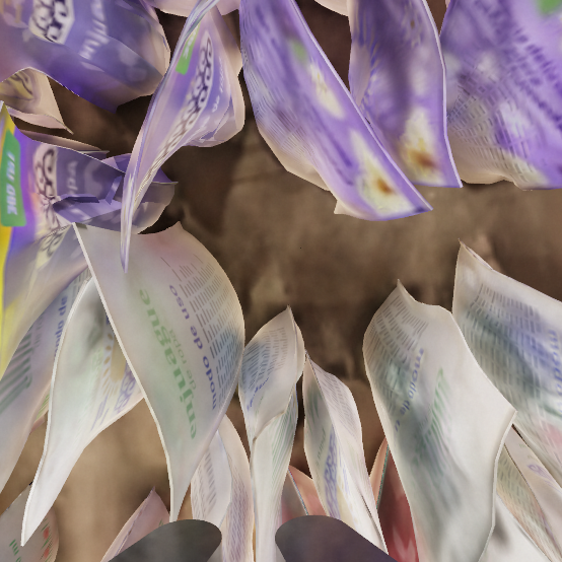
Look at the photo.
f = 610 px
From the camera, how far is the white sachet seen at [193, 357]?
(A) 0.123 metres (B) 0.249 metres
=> (B) 0.249 metres
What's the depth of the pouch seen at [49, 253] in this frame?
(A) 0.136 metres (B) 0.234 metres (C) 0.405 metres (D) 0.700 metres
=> (B) 0.234 metres
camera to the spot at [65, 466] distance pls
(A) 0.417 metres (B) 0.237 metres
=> (B) 0.237 metres
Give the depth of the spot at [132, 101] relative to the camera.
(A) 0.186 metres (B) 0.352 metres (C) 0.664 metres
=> (B) 0.352 metres
